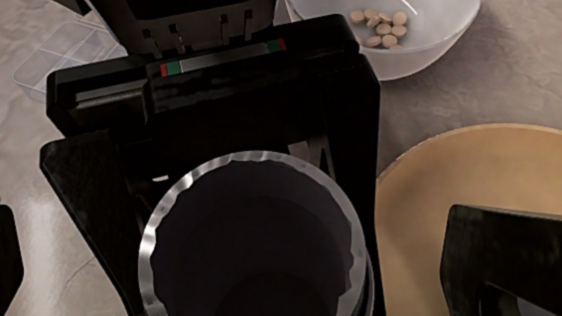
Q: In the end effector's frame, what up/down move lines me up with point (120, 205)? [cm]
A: down 1.2
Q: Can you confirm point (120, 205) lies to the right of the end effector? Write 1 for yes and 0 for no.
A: 0
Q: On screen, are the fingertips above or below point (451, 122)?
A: below
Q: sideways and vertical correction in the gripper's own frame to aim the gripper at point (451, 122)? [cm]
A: right 11.8 / down 3.2
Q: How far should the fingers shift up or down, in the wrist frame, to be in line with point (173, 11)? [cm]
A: up 3.9
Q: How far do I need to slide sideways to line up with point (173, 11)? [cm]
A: left 1.3
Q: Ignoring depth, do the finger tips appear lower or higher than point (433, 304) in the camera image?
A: higher
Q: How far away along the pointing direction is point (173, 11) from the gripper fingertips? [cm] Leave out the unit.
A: 2.2
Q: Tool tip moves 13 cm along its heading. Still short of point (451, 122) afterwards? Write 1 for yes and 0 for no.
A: 1
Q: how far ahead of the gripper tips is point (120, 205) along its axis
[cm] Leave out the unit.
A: 4.0
